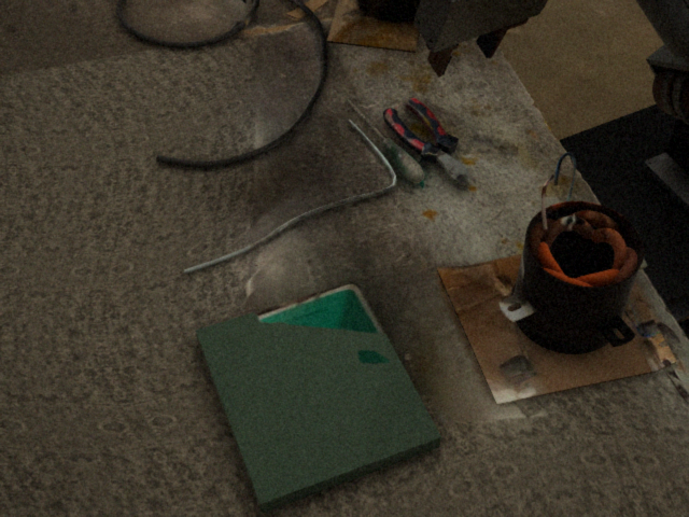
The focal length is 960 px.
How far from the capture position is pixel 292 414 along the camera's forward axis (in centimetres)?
98.6

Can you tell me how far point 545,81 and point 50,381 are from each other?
6.986 ft

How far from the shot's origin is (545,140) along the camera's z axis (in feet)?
4.215

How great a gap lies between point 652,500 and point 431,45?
1.692ft

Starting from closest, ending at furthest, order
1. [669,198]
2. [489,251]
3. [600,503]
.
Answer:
[600,503] < [489,251] < [669,198]

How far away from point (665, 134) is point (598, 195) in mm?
263

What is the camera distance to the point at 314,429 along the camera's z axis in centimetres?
97.4

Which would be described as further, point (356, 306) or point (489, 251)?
point (489, 251)

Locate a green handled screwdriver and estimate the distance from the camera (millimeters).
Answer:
[406,162], 1225 millimeters

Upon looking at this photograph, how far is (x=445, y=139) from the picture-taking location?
49.52 inches

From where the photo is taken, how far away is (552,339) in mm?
1043

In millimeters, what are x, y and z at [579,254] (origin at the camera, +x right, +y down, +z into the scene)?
(262, -4, 1072)

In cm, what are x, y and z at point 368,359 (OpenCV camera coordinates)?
(2.6, 10.8, 103.0)

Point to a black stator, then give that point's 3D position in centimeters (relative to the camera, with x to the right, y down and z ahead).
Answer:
(603, 303), at (26.6, 4.6, 98.9)

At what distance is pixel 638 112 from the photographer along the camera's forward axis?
2.178 metres

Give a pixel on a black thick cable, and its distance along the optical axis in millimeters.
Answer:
[320, 29], 1424 millimeters

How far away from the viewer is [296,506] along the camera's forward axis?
941 mm

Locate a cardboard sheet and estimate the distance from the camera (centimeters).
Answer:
[357, 29], 144.1 centimeters

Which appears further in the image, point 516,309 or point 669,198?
point 669,198

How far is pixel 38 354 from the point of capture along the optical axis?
3.478 feet

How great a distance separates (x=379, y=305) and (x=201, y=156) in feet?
1.104
